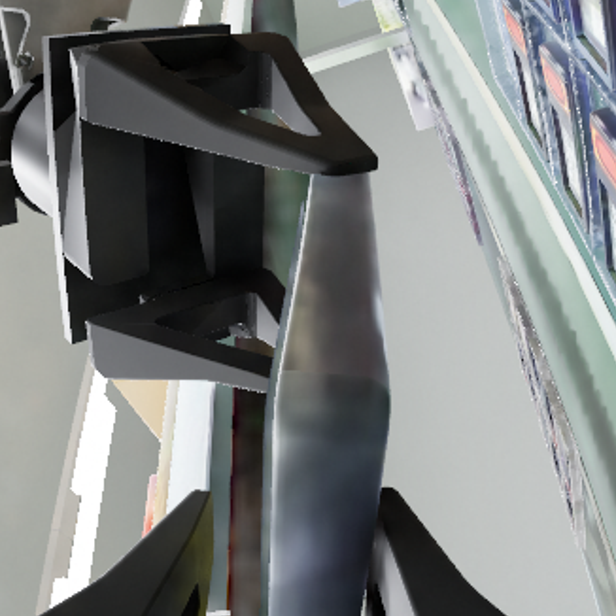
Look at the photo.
the depth at the point at x=295, y=154? (in m) Number only. -> 0.159
Tell me the distance from the camera to the point at x=84, y=84. (in m) Number only. -> 0.181
Distance, the point at x=316, y=108 to the point at x=67, y=163? (in m) Number only. -> 0.080
Say the depth of the point at x=131, y=331. (in m) Number only. -> 0.207
From the camera, how far is the point at x=108, y=363? (in m) Number only. -> 0.215
